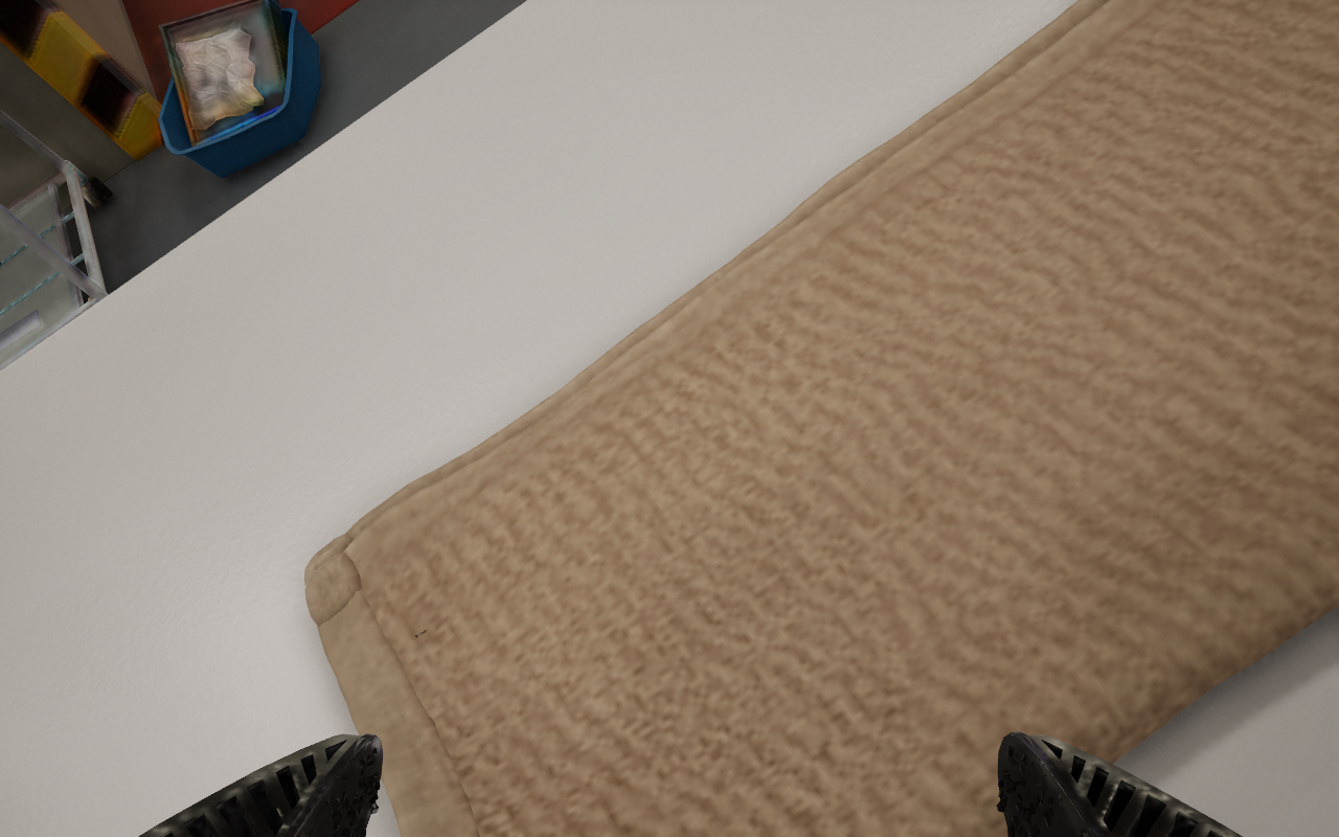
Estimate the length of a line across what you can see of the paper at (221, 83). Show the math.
Physical size ≈ 14.1 cm
Endpoints: (212, 36), (228, 117)
Apparent size = √((228 − 212)² + (117 − 36)²) = 83 px
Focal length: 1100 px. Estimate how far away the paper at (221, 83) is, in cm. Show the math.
Depth = focal length × physical size ÷ apparent size = 1100 × 14.1 ÷ 83 = 186.9 cm
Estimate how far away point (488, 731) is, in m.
0.264
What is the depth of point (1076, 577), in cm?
23.8
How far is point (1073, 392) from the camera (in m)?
0.261
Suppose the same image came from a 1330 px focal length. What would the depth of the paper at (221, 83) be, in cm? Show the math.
Depth = focal length × physical size ÷ apparent size = 1330 × 14.1 ÷ 83 = 225.9 cm
